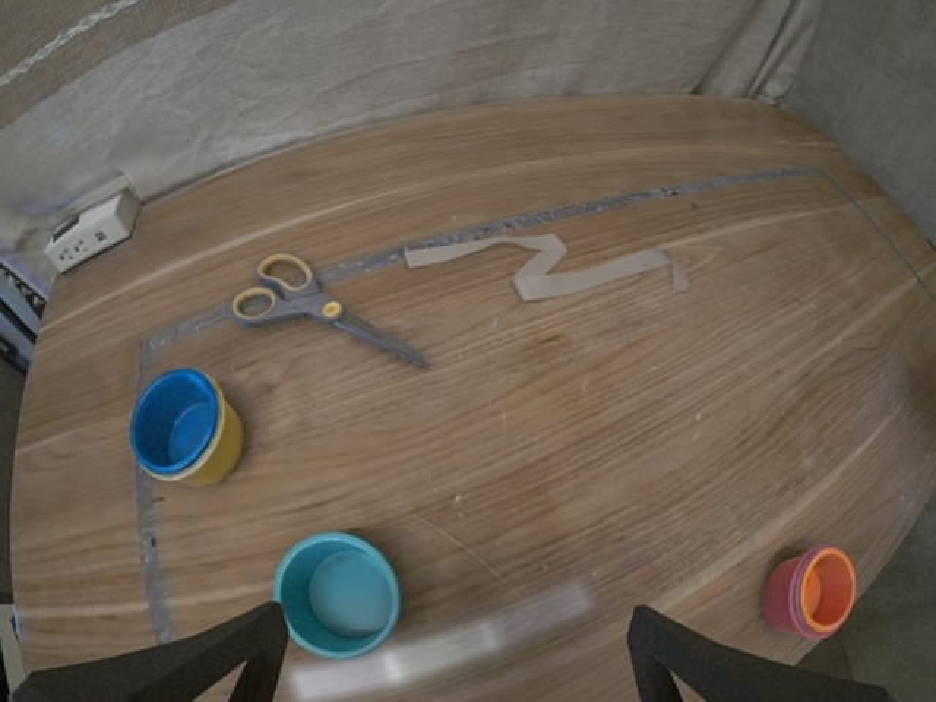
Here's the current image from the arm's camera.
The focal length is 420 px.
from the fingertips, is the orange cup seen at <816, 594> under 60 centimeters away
yes

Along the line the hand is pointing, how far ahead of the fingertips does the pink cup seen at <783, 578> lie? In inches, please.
3.7 inches

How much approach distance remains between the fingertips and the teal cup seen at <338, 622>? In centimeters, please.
10.7 centimeters

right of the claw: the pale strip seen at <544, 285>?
yes

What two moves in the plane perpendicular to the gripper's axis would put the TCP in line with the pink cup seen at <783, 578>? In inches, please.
8.7 inches to the right; 3.7 inches down

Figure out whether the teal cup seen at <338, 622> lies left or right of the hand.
left

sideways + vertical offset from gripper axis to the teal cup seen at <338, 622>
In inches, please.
3.1 inches to the left; 4.3 inches down

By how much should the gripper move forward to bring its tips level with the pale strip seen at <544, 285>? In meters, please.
0.268 meters

